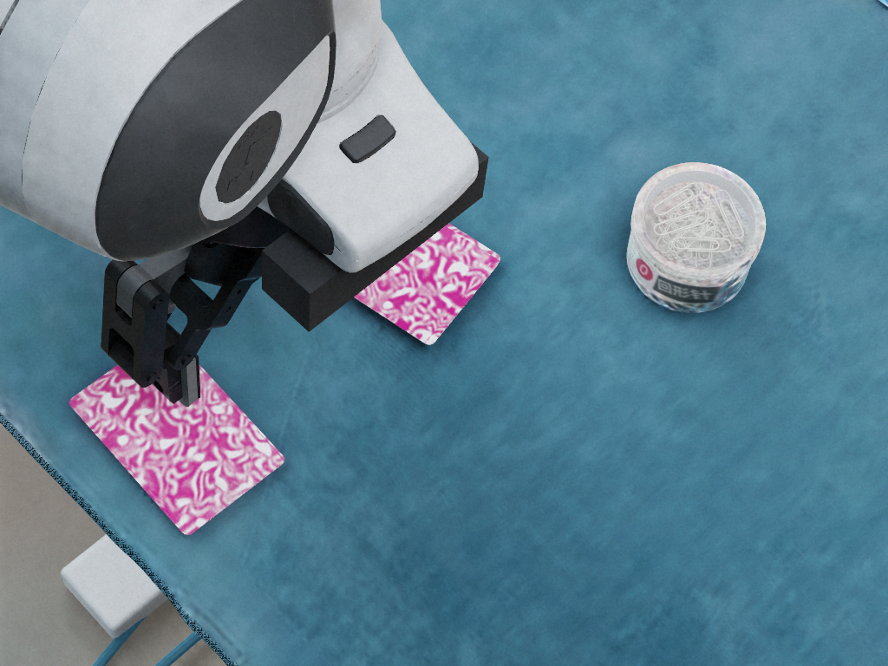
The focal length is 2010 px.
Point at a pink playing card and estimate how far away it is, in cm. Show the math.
Position in the image: (201, 453)
Edges: (129, 473), (223, 390)
Span in pixels = sqrt((223 - 129)^2 + (473 - 390)^2) = 125 px
Actual span: about 5.7 cm
Distance = focal length * actual span / span in pixels = 2010 * 5.7 / 125 = 91.7 cm
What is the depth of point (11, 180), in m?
0.595
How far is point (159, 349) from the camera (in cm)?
79.9
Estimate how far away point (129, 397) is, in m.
0.909
